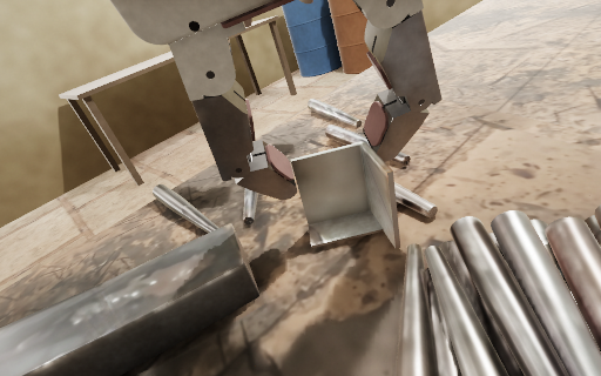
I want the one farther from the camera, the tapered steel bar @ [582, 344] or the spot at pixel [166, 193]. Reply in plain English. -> I think the spot at pixel [166, 193].
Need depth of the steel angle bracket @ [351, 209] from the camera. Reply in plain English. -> Estimated at 32.6 cm.
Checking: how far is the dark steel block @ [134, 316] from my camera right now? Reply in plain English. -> Around 24.7 cm.
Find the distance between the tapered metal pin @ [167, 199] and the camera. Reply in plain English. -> The depth is 44.2 cm.
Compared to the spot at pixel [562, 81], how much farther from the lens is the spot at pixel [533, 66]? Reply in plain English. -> Roughly 6.8 cm farther from the camera.
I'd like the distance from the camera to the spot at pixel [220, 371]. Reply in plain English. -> About 23.3 cm.
